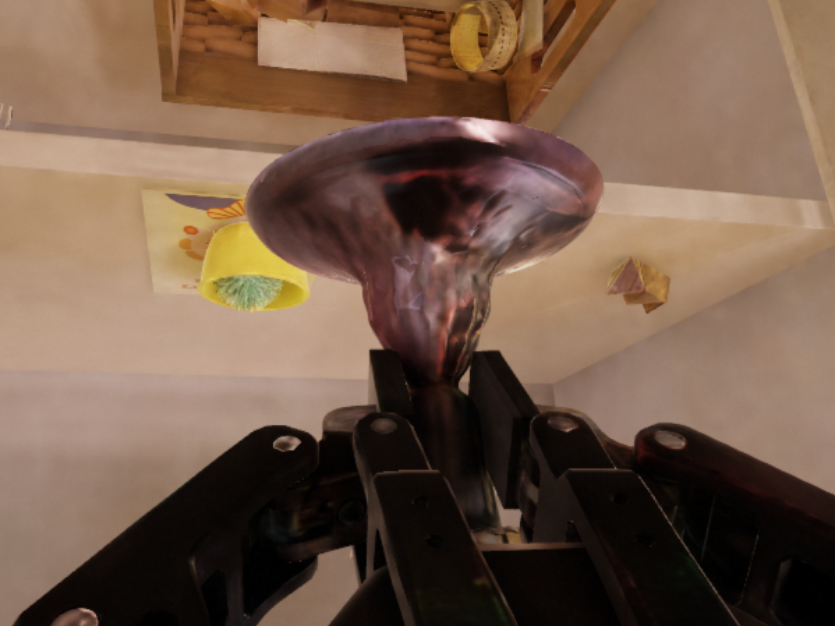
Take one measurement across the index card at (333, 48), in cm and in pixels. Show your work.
Real size: about 12.1 cm
Edge pixels: (258, 42), (404, 55)
Size in pixels = sqrt((404 - 258)^2 + (55 - 42)^2) = 147 px
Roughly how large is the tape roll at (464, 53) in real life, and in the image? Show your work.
Real size: about 5.2 cm
Edge pixels: (483, 0), (483, 70)
Size in pixels = 70 - 0 = 70 px
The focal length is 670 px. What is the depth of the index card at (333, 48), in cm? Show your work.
Depth = focal length * real size / size in pixels = 670 * 12.1 / 147 = 55.1 cm
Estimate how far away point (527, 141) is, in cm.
14.5
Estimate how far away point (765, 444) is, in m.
0.459
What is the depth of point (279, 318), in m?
0.525
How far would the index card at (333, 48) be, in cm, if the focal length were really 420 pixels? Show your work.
Depth = focal length * real size / size in pixels = 420 * 12.1 / 147 = 34.6 cm
